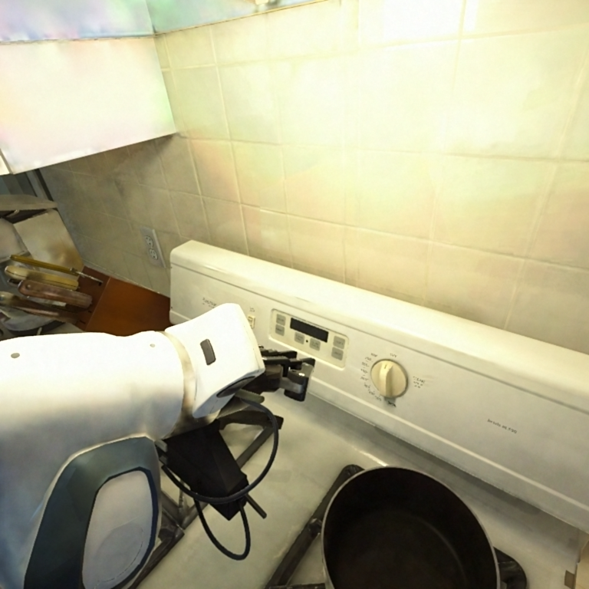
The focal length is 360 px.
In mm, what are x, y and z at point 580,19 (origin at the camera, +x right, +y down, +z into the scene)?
(243, -234, 309)

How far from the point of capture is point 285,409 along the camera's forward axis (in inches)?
27.74

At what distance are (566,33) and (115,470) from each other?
0.493 metres

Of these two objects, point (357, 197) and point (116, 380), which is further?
point (357, 197)

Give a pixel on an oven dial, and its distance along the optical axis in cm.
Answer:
(384, 370), 47.9 cm

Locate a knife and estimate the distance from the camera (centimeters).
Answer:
(50, 310), 66.5 centimeters

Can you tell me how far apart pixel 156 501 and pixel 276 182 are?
48.6 centimetres

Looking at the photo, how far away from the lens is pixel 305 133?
1.711 feet

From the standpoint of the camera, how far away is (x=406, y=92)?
0.417 metres

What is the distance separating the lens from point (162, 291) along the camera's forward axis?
1.063 m

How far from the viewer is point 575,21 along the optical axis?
312 millimetres

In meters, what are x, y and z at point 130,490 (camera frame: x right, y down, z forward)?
(-0.103, 0.124, 0.230)

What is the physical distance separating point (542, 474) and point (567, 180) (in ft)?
1.044

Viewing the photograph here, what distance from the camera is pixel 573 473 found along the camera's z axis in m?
0.388

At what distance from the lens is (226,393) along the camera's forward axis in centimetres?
29.2

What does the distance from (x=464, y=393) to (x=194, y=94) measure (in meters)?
0.615

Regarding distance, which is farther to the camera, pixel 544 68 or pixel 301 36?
pixel 301 36

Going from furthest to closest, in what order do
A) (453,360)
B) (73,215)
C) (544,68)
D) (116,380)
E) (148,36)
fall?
(73,215) → (148,36) → (453,360) → (544,68) → (116,380)

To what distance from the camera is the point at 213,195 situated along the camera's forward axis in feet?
2.335
